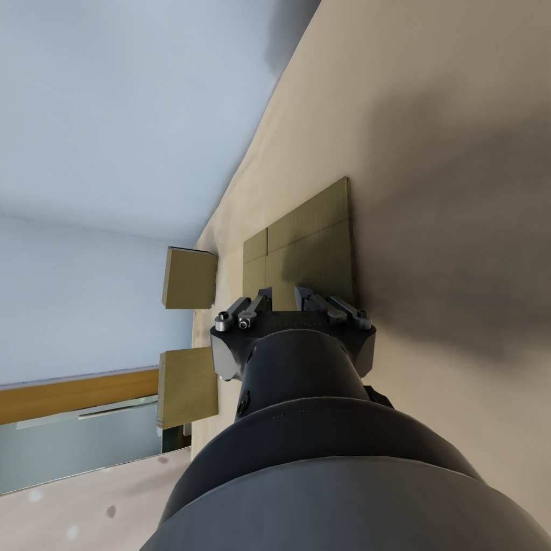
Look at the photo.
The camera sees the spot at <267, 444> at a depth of 3.4 centimeters.
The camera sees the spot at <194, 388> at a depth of 41.1 centimeters.
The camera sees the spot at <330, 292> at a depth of 19.1 centimeters.
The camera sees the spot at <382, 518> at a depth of 2.2 centimeters.
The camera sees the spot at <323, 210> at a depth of 20.7 centimeters.
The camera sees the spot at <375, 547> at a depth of 2.0 centimeters.
